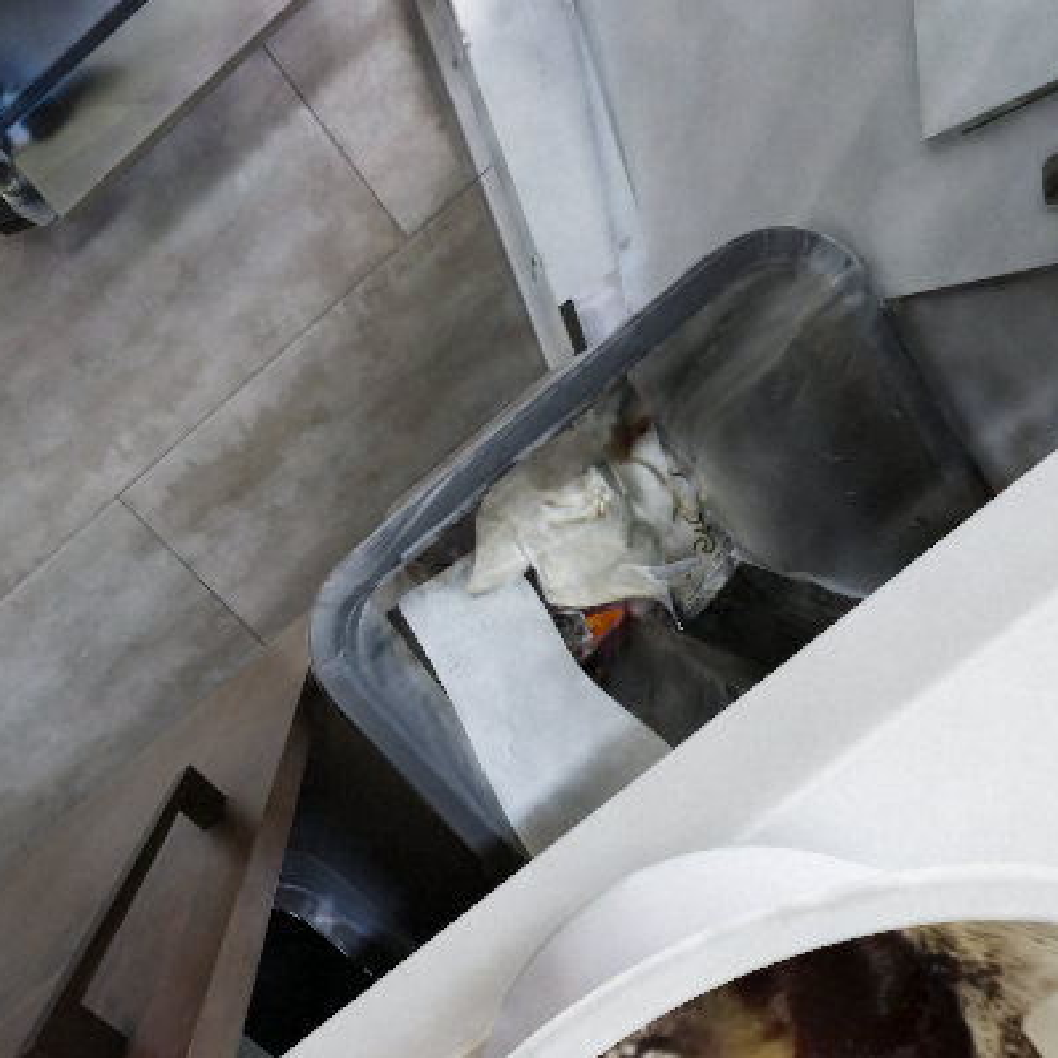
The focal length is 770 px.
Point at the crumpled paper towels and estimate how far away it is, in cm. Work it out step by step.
Pixel: (580, 532)
Edge pixels: (578, 608), (602, 449)
Size in pixels = sqrt((602 - 578)^2 + (608 - 449)^2) = 161 px
True size ≈ 12.8 cm
Distance = focal length * true size / size in pixels = 770 * 12.8 / 161 = 61.2 cm
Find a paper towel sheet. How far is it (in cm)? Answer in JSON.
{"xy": [535, 790], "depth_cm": 57.5}
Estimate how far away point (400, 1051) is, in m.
0.172
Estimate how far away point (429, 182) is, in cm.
87.9
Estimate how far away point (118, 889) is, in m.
0.347
